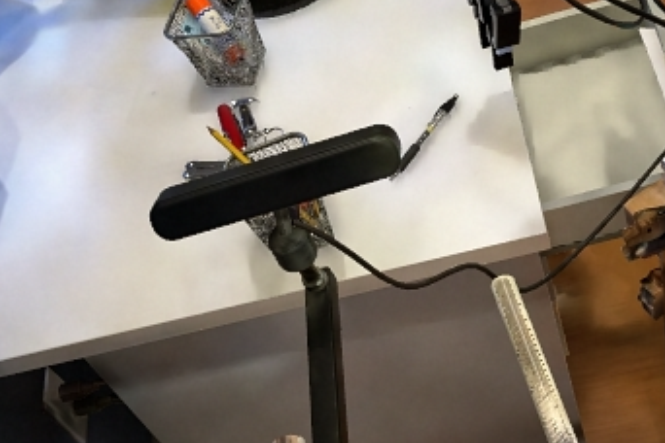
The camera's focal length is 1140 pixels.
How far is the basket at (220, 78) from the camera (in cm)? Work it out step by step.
Real span ≈ 10.6 cm
Opposite edges: (177, 47), (256, 26)
Span in pixels = √((256 − 177)² + (47 − 26)²) = 82 px
Depth = focal length × real span ÷ span in pixels = 1140 × 10.6 ÷ 82 = 147.4 cm
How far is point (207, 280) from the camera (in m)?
1.31
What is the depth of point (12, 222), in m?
1.45
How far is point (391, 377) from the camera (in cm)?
154.6
